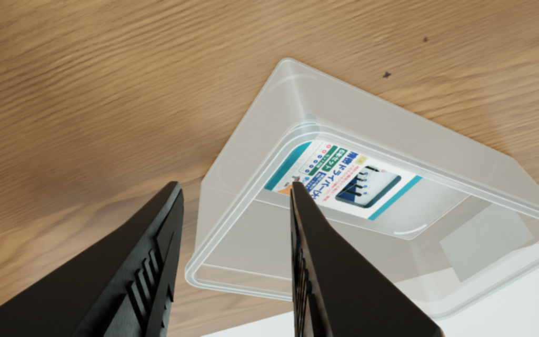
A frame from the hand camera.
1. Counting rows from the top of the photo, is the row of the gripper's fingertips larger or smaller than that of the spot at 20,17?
Larger.
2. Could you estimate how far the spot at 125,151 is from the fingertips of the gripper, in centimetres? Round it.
25 centimetres.
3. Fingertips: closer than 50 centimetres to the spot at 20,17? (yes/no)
Yes.
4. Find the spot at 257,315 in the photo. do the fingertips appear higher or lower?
Higher.
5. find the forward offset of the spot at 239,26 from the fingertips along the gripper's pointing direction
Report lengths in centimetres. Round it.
18 centimetres.
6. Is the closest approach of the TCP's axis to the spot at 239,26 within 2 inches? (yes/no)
Yes.
